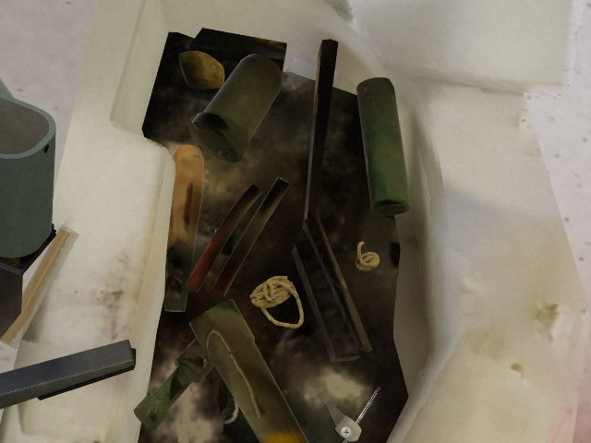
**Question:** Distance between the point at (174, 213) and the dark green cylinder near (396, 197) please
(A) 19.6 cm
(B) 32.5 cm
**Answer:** (A)

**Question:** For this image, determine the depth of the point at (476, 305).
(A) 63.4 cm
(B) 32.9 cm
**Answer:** (A)

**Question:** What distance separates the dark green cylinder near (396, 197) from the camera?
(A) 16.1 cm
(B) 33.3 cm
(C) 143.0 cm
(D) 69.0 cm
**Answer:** (D)

